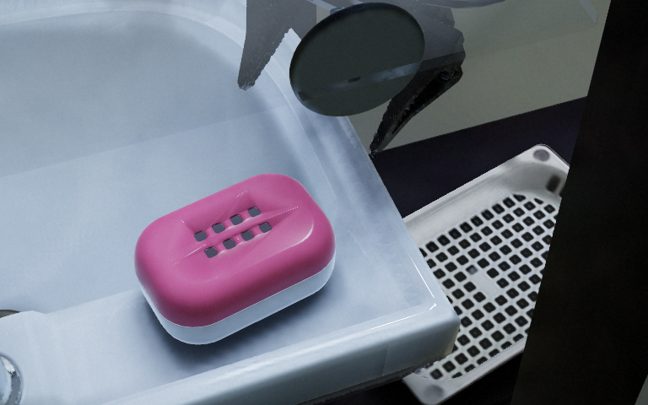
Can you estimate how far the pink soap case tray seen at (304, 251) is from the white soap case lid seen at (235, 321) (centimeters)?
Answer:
5.7 cm
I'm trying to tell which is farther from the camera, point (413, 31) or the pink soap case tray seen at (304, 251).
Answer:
the pink soap case tray seen at (304, 251)
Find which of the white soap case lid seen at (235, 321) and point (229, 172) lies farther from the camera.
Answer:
point (229, 172)
